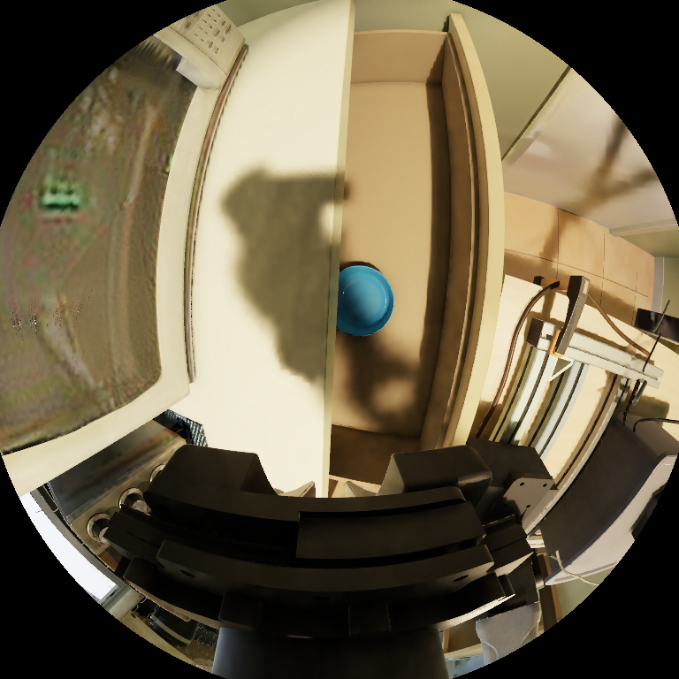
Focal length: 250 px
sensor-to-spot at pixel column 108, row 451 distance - 8.5 in.
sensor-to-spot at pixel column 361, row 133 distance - 14.0 in.
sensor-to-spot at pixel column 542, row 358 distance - 10.6 in.
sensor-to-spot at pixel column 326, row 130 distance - 7.1 in.
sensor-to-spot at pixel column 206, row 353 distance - 10.9 in.
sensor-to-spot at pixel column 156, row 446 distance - 10.3 in.
